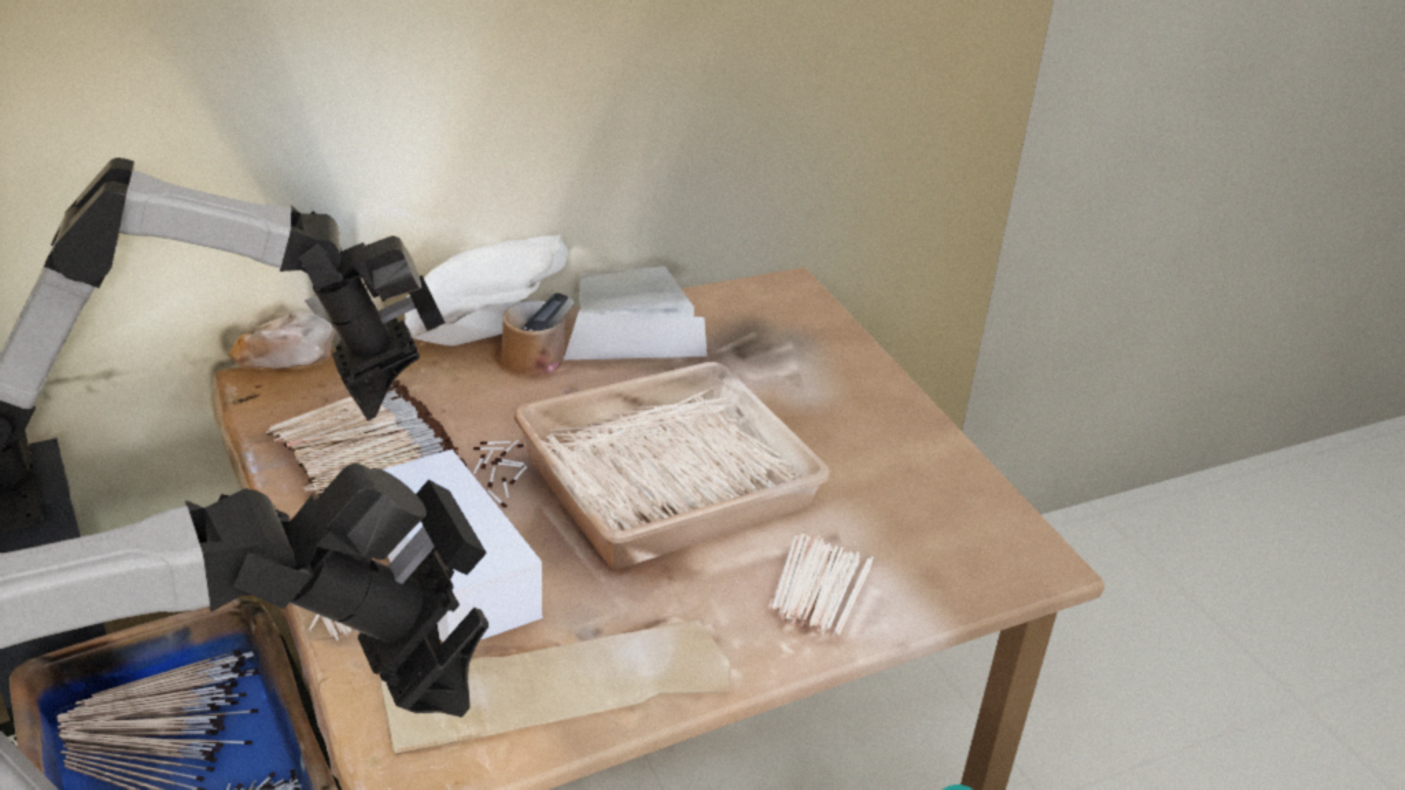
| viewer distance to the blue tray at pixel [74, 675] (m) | 1.7 |
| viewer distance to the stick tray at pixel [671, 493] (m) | 1.7 |
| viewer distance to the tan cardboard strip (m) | 1.4 |
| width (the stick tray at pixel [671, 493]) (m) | 0.3 |
